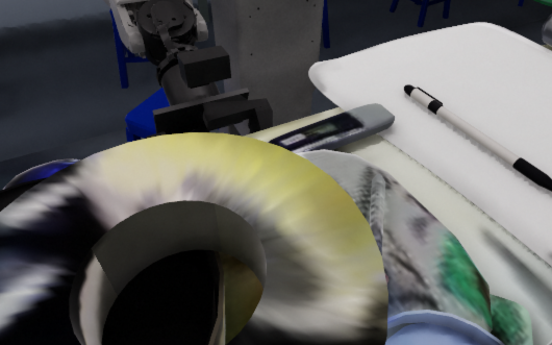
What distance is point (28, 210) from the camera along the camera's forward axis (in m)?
0.13

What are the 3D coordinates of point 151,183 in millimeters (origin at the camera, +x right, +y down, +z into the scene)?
(-42, 4, 140)

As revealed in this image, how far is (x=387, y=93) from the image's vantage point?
1.185 ft

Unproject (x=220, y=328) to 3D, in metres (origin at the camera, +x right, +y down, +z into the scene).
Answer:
(-0.018, 0.052, 0.140)

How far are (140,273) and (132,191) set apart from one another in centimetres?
3.4

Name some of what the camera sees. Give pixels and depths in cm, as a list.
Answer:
- white pen [430, 101]: 33.6 cm

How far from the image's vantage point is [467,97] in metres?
0.36

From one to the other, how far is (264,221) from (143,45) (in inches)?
16.16

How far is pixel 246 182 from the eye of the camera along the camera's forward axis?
0.14 meters

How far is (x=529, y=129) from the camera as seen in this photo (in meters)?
0.32

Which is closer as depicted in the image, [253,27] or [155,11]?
[155,11]

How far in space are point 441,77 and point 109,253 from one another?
350 millimetres

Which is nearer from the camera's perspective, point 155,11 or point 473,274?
point 473,274

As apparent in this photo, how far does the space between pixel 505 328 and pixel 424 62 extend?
28.4 centimetres

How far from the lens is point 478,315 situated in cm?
19.4

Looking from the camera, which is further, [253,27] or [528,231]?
[253,27]

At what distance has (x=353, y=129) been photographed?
30.8cm

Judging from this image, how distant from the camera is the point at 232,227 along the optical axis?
13.9 centimetres
